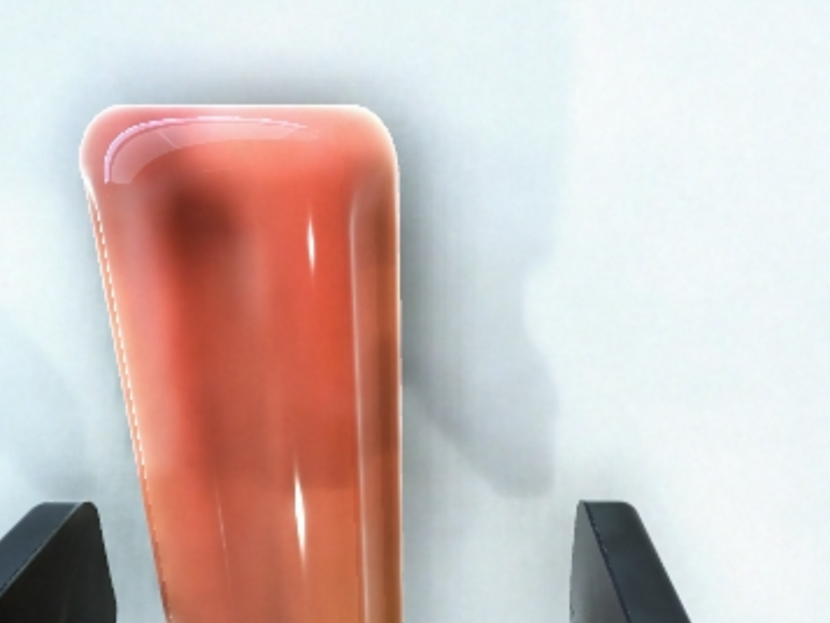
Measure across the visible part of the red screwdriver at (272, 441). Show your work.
Physical size ≈ 2.8 cm
Edge pixels: (132, 444), (401, 440)
Size in the image = √((401 - 132)² + (444 - 440)²) = 269 px
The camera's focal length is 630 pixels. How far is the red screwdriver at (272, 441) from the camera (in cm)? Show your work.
Depth = focal length × physical size / size in the image = 630 × 2.8 / 269 = 6.6 cm
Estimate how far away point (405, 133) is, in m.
0.078
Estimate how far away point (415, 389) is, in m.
0.090
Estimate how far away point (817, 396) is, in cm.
9.0
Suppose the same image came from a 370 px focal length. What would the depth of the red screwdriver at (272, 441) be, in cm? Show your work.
Depth = focal length × physical size / size in the image = 370 × 2.8 / 269 = 3.9 cm
